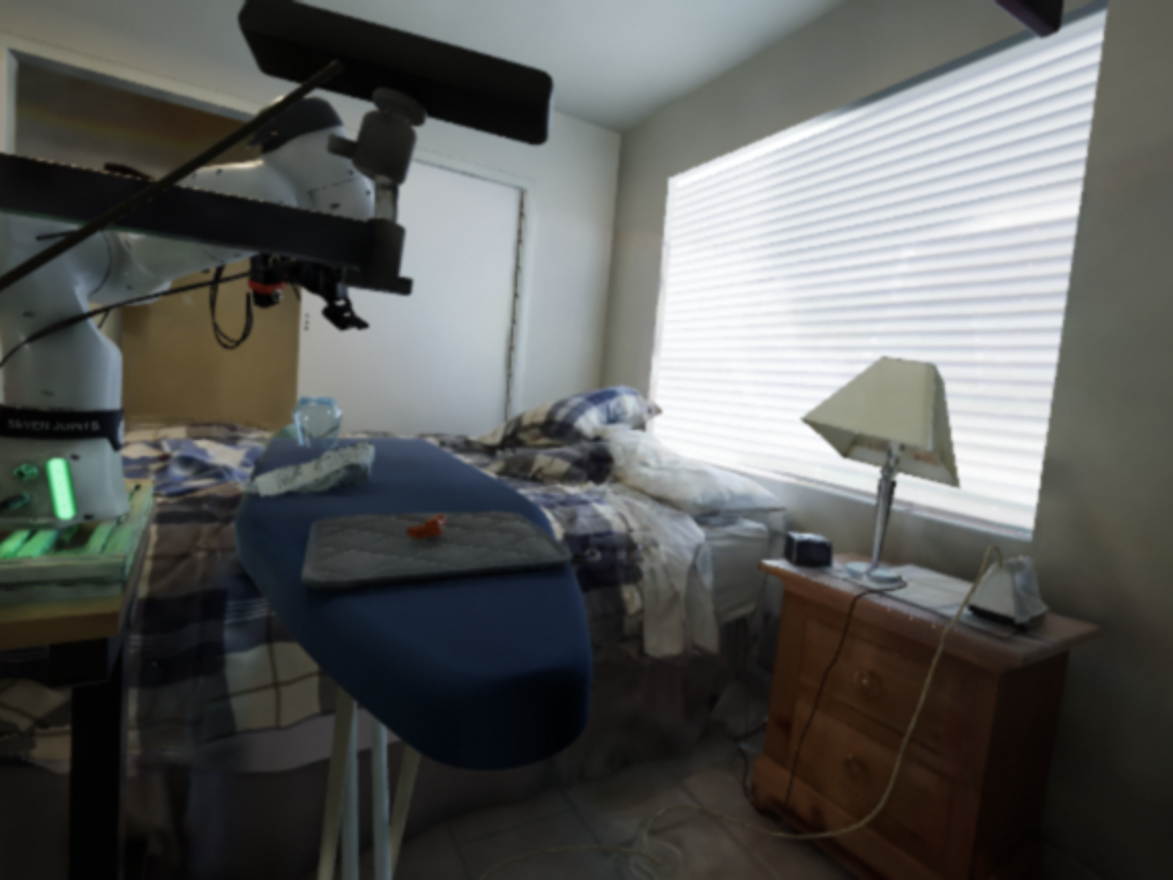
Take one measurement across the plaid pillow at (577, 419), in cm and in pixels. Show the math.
Physical span ≈ 79.7 cm
Edge pixels: (482, 444), (653, 401)
Apparent span = √((653 - 482)² + (444 - 401)²) = 176 px
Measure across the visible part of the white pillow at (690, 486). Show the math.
Physical span ≈ 49.0 cm
Edge pixels: (629, 466), (769, 513)
Apparent span = √((769 - 629)² + (513 - 466)²) = 148 px
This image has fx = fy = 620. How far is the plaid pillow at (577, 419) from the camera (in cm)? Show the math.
Distance from the camera = focal length · physical span / apparent span = 620 · 79.7 / 176 = 280.8 cm
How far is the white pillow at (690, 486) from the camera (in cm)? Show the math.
Distance from the camera = focal length · physical span / apparent span = 620 · 49.0 / 148 = 205.3 cm
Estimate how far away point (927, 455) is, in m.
1.55
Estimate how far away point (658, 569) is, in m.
1.69
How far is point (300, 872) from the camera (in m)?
1.30
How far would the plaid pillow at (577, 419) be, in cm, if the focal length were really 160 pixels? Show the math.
Distance from the camera = focal length · physical span / apparent span = 160 · 79.7 / 176 = 72.5 cm
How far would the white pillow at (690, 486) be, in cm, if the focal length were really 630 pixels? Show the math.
Distance from the camera = focal length · physical span / apparent span = 630 · 49.0 / 148 = 208.6 cm
